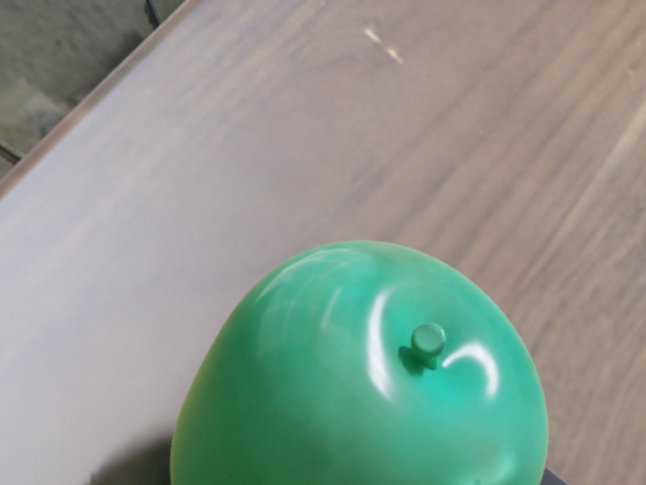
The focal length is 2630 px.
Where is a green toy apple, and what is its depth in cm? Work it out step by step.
Position in the image: (371, 372)
Edges: (179, 412), (547, 412)
Span in pixels = 547 - 179 = 368 px
Real span ≈ 7.3 cm
Depth = focal length * real span / span in pixels = 2630 * 7.3 / 368 = 52.2 cm
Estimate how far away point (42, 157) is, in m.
0.578
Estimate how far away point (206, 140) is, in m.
0.613
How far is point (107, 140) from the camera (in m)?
0.593
